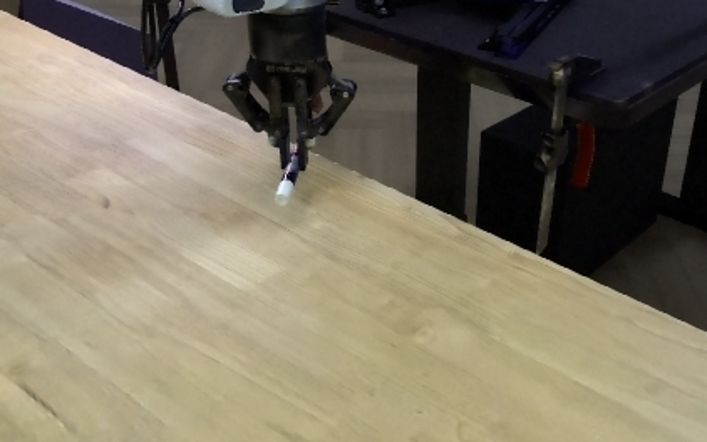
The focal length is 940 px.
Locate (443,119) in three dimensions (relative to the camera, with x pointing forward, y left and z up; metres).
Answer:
(1.354, -0.130, 0.146)

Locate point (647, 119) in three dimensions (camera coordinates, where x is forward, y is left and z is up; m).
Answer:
(2.056, -0.659, 0.229)

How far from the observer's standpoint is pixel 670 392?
0.731 m

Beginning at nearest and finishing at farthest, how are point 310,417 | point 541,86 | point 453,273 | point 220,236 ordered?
point 310,417 < point 453,273 < point 220,236 < point 541,86

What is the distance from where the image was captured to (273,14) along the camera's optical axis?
35.26 inches

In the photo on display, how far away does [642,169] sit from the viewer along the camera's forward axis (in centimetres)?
213.3

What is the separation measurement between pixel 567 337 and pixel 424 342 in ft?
0.410

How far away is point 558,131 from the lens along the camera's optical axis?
1.123 metres

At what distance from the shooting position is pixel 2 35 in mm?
1450

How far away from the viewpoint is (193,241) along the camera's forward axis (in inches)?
37.15

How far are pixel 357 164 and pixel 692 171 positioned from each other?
91.1 cm

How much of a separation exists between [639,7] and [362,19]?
412mm

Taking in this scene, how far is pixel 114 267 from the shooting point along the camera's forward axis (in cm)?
90.6

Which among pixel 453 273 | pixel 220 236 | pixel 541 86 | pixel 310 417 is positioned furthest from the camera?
pixel 541 86

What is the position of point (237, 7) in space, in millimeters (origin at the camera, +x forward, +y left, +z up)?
(850, 100, 187)

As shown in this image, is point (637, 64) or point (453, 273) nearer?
point (453, 273)

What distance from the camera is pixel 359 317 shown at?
0.830m

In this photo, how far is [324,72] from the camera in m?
0.937

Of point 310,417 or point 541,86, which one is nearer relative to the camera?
point 310,417

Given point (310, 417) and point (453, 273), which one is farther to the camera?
point (453, 273)

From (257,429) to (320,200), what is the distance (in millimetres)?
357

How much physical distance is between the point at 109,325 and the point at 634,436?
1.467 ft

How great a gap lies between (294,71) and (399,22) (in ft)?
1.308
